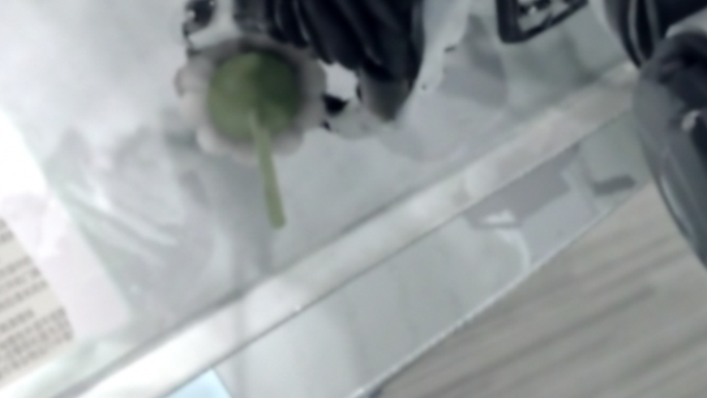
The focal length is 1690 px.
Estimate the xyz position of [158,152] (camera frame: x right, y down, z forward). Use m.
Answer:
(-0.075, -0.018, 0.651)

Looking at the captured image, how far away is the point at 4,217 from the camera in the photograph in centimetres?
59.7

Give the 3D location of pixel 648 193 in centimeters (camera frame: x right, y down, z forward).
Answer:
(38.3, -0.7, 220.5)

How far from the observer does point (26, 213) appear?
603mm

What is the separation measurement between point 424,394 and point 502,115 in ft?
3.524

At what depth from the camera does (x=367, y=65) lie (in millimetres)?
565

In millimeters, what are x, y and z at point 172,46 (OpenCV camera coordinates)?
(-73, -62, 680)

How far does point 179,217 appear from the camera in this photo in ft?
2.107

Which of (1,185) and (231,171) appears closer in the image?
(1,185)

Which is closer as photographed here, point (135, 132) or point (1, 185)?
point (1, 185)

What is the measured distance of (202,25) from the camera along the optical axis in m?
0.579

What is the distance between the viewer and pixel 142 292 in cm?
61.7

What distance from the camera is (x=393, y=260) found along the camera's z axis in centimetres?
69.3

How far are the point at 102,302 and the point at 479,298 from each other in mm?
180

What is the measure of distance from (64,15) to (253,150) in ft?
0.329

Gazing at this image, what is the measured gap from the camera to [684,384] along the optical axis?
2.075 m

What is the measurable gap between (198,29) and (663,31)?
248 mm

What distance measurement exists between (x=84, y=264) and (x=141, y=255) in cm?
2.5

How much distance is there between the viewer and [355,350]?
2.166 ft

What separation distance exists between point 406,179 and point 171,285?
0.138 metres
